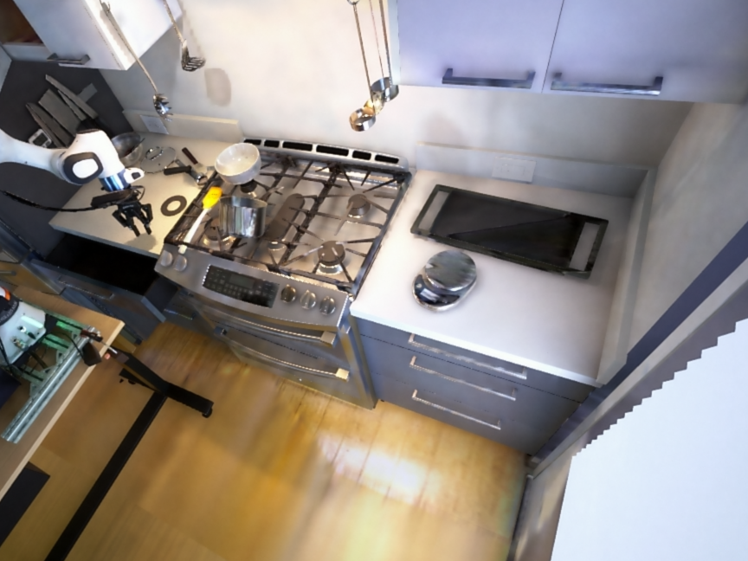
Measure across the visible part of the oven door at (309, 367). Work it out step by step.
Real size ≈ 73.7 cm
Edge pixels: (213, 331), (368, 389)
Size in the image = √((368 - 213)² + (389 - 331)²) = 165 px
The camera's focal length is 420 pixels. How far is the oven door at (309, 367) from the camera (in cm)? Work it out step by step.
Depth = focal length · real size / size in the image = 420 · 73.7 / 165 = 187.6 cm
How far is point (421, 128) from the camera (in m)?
1.407
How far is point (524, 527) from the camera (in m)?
1.589
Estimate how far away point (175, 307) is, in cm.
218.3
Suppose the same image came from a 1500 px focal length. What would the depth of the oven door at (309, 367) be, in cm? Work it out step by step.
Depth = focal length · real size / size in the image = 1500 · 73.7 / 165 = 670.0 cm
